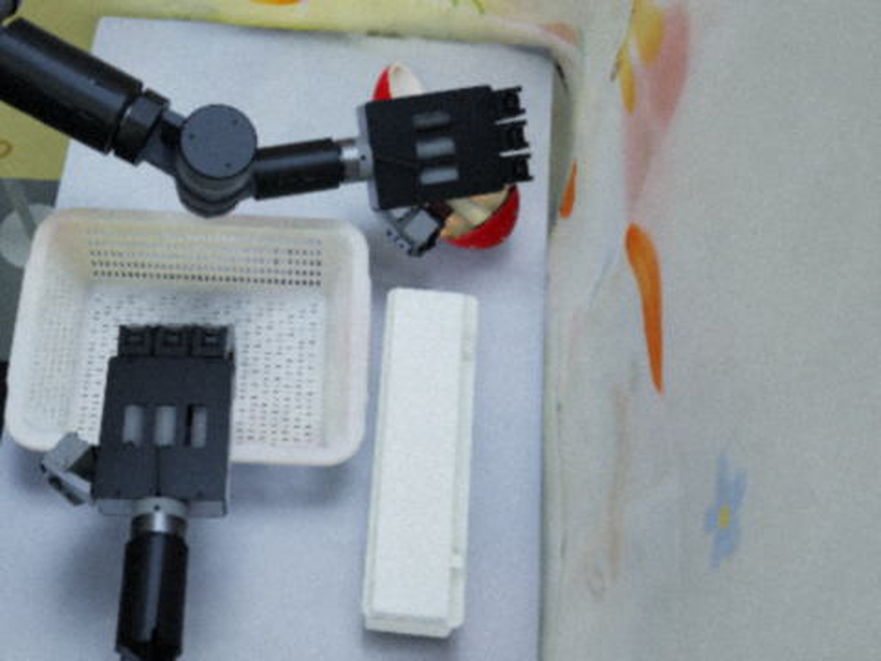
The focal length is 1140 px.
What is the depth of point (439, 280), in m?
1.281
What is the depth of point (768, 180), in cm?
57.7
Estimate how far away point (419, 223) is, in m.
1.114
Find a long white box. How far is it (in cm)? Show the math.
Position in the image: (424, 456)
Edges: (411, 633), (431, 290)
Size in pixels = √((431 - 411)² + (633 - 290)²) = 344 px
True size ≈ 34.3 cm
Depth = focal length · true size / size in pixels = 1140 · 34.3 / 344 = 113.7 cm
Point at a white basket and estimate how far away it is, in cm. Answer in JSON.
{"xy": [336, 421], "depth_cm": 114.5}
